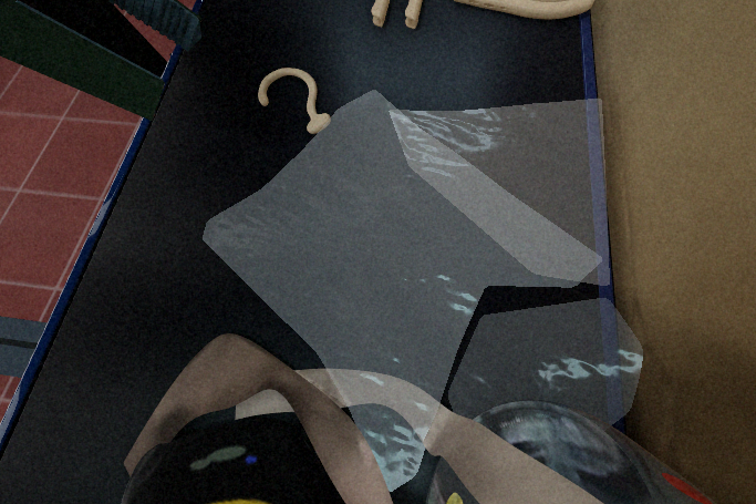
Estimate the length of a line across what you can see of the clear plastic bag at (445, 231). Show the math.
Actual size: about 28.3 cm
Edges: (312, 347), (600, 99)
Apparent size = sqrt((600 - 312)^2 + (347 - 99)^2) = 380 px
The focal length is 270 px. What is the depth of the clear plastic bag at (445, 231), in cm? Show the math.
Depth = focal length * actual size / apparent size = 270 * 28.3 / 380 = 20.1 cm
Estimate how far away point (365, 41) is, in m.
0.257
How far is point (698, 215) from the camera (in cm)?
14.3
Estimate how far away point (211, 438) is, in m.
0.157
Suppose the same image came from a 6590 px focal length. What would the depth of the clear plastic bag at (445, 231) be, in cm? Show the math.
Depth = focal length * actual size / apparent size = 6590 * 28.3 / 380 = 490.8 cm
